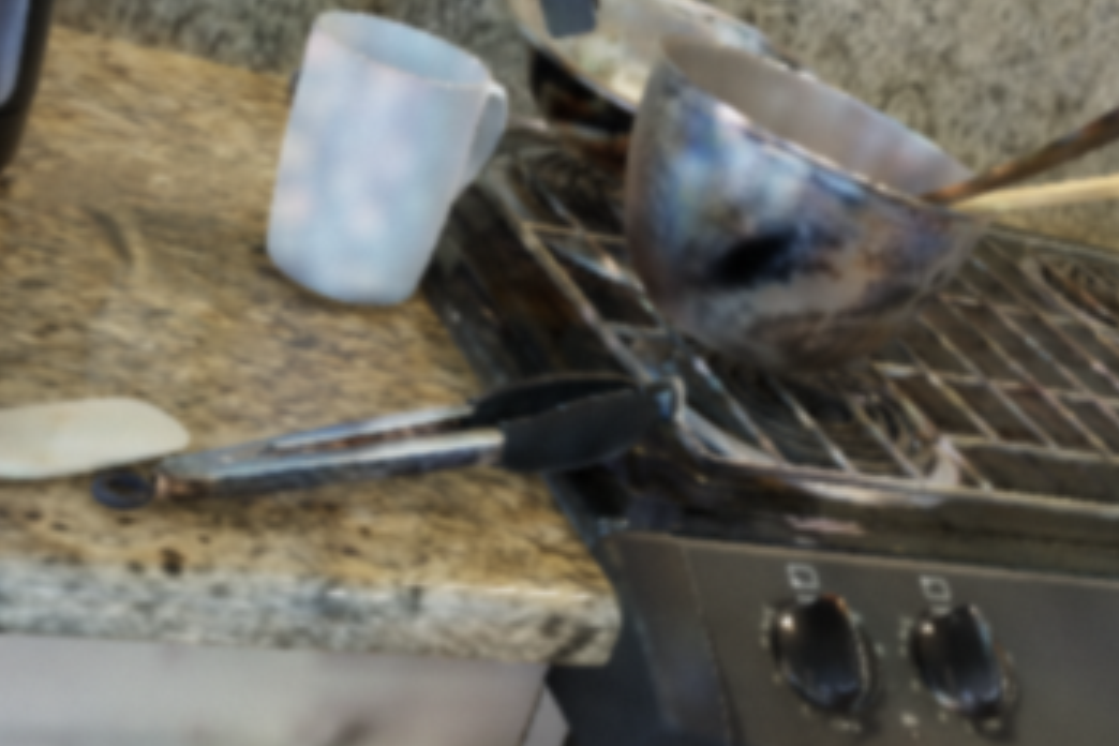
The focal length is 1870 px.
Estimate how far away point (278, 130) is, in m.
1.140
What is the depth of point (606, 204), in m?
1.153
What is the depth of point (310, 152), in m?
0.913
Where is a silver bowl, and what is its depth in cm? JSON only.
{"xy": [815, 220], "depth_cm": 88.2}
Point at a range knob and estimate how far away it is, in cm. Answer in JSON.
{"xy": [972, 683], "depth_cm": 83.9}
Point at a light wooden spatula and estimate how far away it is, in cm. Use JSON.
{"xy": [1008, 197], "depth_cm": 94.0}
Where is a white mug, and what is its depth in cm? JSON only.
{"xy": [358, 123], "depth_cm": 89.7}
